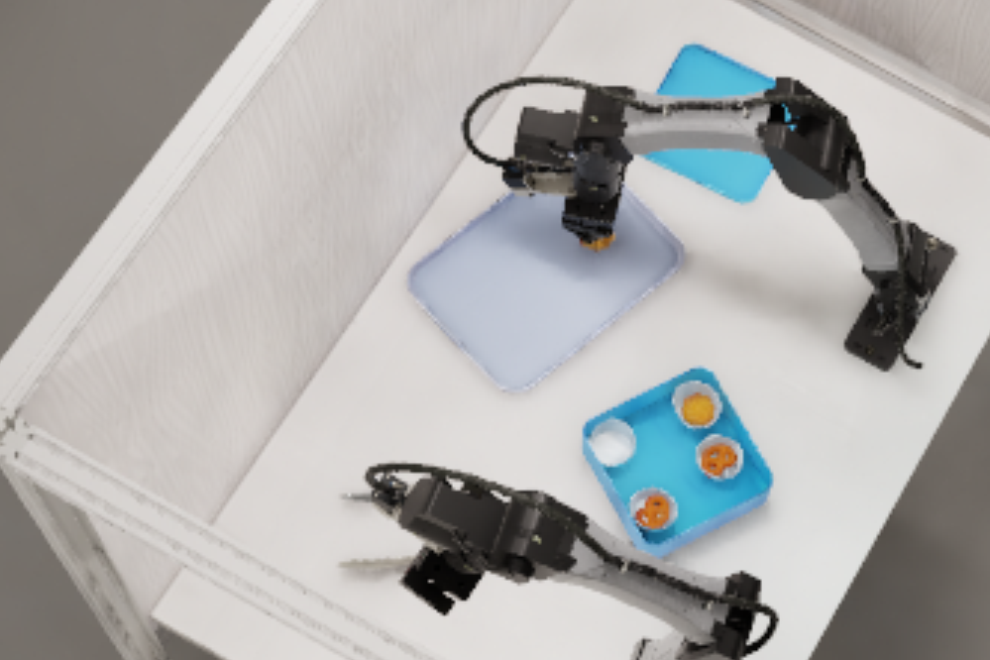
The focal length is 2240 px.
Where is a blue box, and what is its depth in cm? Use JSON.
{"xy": [697, 515], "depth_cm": 276.7}
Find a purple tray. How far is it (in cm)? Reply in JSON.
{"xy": [533, 298], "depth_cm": 284.1}
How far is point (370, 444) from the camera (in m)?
2.753
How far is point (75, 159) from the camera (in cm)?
363.7
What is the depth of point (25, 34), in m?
3.703
